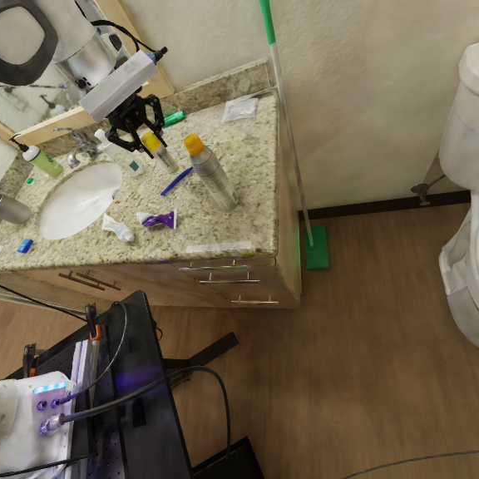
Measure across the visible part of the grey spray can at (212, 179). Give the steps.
Real size: about 5.0 cm
Opposite edges: (204, 185), (224, 172)
Size in pixels = sqrt((224 - 204)^2 + (185 - 172)^2) = 24 px
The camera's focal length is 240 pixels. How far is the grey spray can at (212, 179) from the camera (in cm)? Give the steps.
Depth = focal length * real size / size in pixels = 240 * 5.0 / 24 = 50.0 cm
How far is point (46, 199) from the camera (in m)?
0.97
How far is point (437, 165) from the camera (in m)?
0.96
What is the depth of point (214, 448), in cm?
106.7
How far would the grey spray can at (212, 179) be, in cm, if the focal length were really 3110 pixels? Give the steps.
Depth = focal length * real size / size in pixels = 3110 * 5.0 / 24 = 647.9 cm
